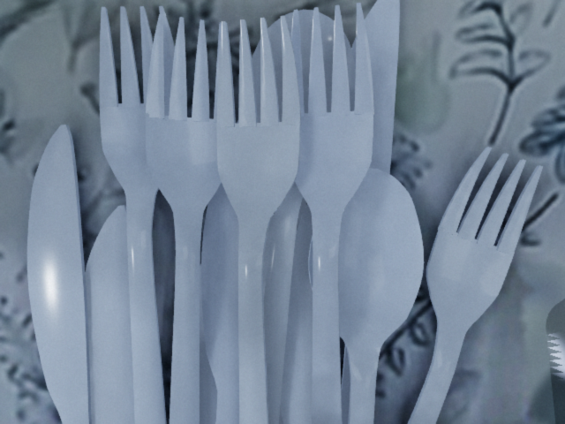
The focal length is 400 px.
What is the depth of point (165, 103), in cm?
11.6
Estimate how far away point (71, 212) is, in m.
0.116
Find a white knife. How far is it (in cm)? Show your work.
Position in the image: (48, 209)
Endpoints: (27, 277), (84, 273)
Apparent size = √((84 - 27)² + (277 - 273)²) = 57 px
Real size ≈ 1.7 cm
Distance from the camera = focal length × real size / apparent size = 400 × 1.7 / 57 = 11.9 cm
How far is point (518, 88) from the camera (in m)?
0.122
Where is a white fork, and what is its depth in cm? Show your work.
Position in the image: (455, 297)
Endpoints: (426, 278), (494, 300)
Apparent size = √((494 - 426)² + (300 - 278)²) = 71 px
Real size ≈ 2.1 cm
Distance from the camera = focal length × real size / apparent size = 400 × 2.1 / 71 = 11.8 cm
